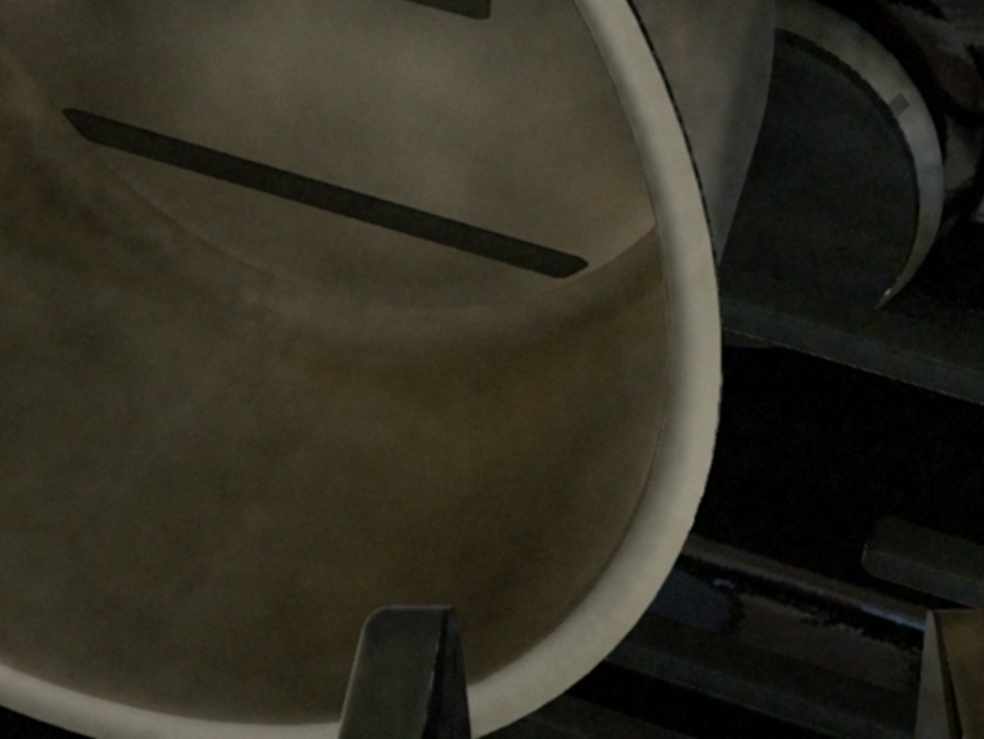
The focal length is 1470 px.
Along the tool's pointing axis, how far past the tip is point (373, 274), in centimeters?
About 15.9 cm.
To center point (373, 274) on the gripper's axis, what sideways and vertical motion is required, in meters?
0.063 m left / 0.068 m down.
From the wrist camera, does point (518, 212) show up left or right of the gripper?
Left.
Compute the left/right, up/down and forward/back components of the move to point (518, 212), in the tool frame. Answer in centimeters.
3.2 cm left / 4.8 cm down / 15.0 cm forward.
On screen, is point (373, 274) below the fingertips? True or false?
False.
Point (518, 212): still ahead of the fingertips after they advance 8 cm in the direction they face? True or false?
True.
